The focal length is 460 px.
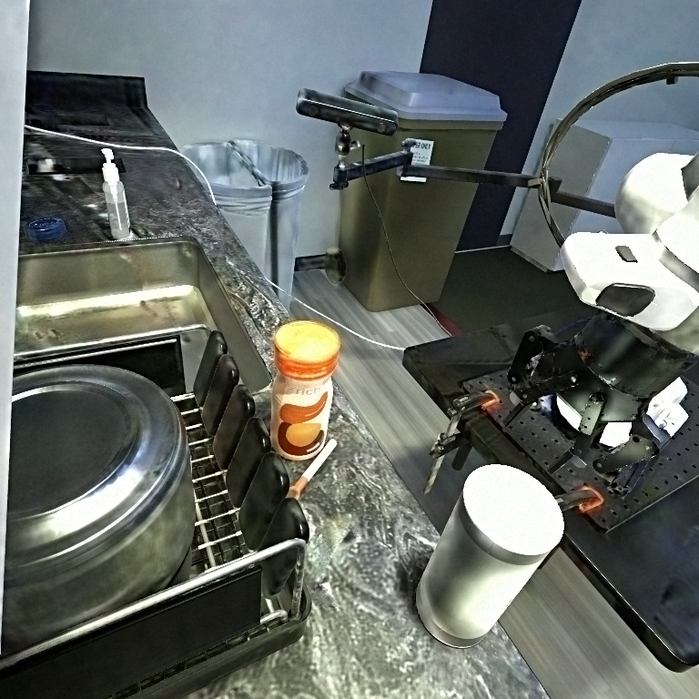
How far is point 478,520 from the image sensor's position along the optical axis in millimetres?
349

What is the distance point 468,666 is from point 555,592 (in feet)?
3.752

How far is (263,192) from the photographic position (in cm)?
168.9

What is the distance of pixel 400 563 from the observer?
49.8 centimetres

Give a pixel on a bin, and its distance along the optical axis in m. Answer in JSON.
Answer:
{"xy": [288, 192], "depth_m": 1.767}

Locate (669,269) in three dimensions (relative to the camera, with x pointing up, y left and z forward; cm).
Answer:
(5.1, -20.6, 29.8)

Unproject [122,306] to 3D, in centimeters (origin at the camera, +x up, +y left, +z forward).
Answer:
(9.7, 50.8, 103.4)

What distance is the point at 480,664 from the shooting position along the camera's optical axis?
432 millimetres

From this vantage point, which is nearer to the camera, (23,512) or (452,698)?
(23,512)

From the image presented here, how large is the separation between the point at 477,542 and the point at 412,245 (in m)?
2.033

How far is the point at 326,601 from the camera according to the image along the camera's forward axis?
1.502ft

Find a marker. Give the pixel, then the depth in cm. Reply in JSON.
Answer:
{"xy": [329, 448], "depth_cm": 59.6}

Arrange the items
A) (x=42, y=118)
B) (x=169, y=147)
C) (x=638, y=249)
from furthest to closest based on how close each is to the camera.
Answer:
(x=42, y=118) > (x=169, y=147) > (x=638, y=249)

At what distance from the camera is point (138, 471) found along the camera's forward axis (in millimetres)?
281

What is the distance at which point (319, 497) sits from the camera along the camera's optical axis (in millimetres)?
549

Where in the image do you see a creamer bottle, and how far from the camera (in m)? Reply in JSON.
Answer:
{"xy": [295, 420], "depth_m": 0.535}

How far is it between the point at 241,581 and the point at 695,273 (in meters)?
0.353

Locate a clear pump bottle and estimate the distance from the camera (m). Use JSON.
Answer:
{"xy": [118, 227], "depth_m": 0.959}

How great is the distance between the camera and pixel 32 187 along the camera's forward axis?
3.665 feet

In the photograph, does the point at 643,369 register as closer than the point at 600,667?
Yes

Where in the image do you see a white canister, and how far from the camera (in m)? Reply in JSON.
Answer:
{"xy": [486, 575], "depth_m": 0.359}

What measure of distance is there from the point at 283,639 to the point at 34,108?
1.957 m
